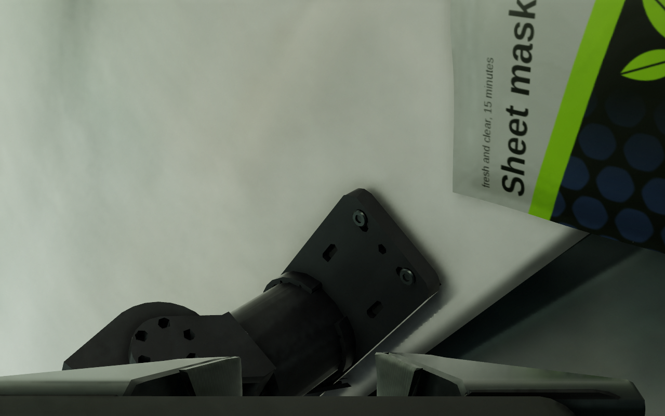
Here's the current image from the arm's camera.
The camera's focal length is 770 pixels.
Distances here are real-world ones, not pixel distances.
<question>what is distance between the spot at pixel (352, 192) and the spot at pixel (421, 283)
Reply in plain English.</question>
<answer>About 2.4 inches.</answer>
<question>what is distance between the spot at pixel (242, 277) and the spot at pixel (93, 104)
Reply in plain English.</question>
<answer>About 7.1 inches.</answer>
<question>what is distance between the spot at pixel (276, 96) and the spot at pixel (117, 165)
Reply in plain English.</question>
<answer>About 7.9 inches.</answer>
